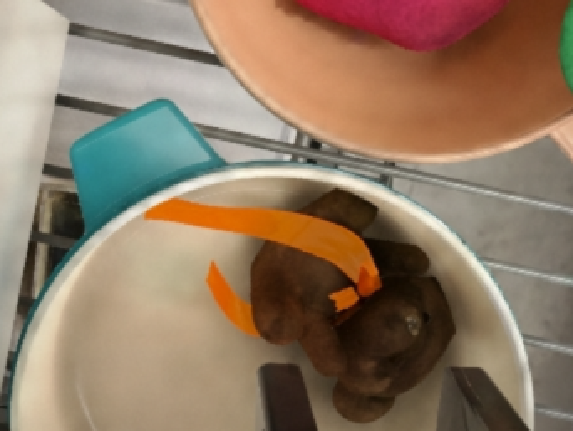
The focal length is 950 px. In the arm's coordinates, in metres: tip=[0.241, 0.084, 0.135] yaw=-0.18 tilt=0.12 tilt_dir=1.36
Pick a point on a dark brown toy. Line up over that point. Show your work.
Dark brown toy: at (325, 262)
Going straight down, the gripper lands at: (308, 314)
Offset right in the picture: about 0.004 m
Offset up in the picture: about 0.014 m
Picture right, in the arm's axes = (cos(yaw), sin(yaw)) = (cos(-0.18), sin(-0.18)) = (0.984, -0.179)
Picture up, in the arm's axes = (-sin(yaw), cos(yaw)) = (0.179, 0.984)
Move = offset right * picture right + offset up * picture up = 0.004 * (0.984, -0.179) + 0.014 * (0.179, 0.984) = (0.006, 0.013) m
Goal = tip + move = (0.241, 0.084) + (0.006, 0.013) = (0.247, 0.097) m
Distance to move = sqrt(0.006^2 + 0.013^2) = 0.014 m
Lined up before the move (within 0.02 m)? 0.014 < 0.02, so yes
